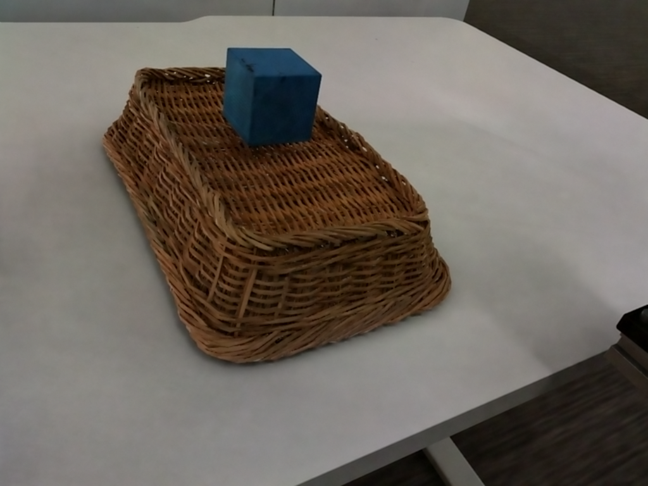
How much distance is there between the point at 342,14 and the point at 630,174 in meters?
0.538

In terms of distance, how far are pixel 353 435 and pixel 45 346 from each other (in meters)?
0.178

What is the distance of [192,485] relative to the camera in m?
0.249

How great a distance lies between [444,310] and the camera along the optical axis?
14.51 inches

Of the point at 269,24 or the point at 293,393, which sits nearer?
the point at 293,393

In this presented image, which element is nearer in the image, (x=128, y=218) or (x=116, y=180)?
(x=128, y=218)

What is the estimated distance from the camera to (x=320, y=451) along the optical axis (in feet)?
0.892

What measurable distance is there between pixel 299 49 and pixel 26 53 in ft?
1.101

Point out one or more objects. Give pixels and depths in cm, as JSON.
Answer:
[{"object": "brown wicker basket", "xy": [236, 237], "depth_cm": 28.6}, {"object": "blue cube", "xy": [283, 99], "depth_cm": 35.1}]

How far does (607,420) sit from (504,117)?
3.115ft

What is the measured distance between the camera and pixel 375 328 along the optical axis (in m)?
0.345

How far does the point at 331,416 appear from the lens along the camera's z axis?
289 mm

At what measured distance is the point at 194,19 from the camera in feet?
2.513

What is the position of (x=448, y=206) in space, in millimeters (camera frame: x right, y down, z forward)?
(112, -33, 475)

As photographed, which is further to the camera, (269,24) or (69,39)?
(269,24)

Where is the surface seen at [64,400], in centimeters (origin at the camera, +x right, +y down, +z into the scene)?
(-13.4, 8.1, 27.2)

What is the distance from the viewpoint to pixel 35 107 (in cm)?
50.0

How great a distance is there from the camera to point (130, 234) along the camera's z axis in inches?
14.97
